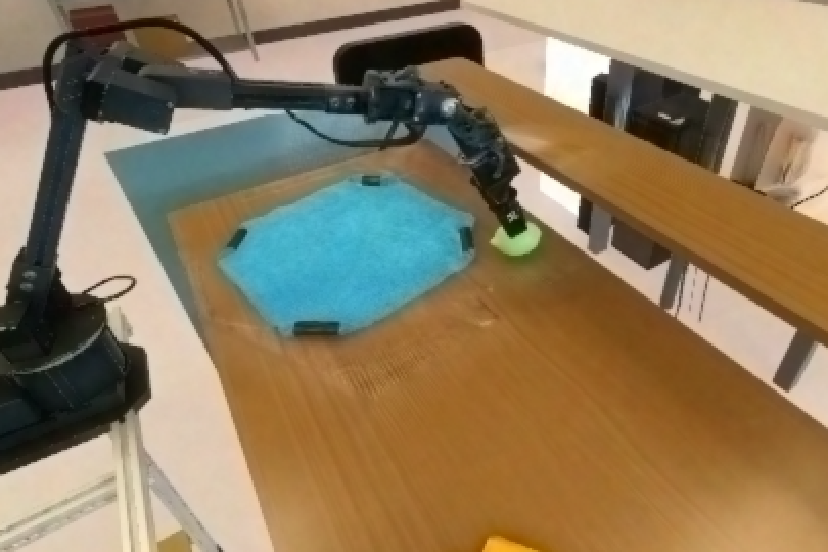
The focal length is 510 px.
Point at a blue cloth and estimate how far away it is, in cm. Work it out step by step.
Pixel: (366, 268)
Edge pixels: (248, 298), (456, 208)
Size in pixels = √((456 − 248)² + (298 − 208)²) = 227 px
Real size ≈ 29.1 cm
Distance from the camera = focal length × real size ÷ size in pixels = 510 × 29.1 ÷ 227 = 65.4 cm
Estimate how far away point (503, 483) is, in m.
0.410
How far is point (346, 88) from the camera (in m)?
0.462
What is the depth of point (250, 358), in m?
0.520
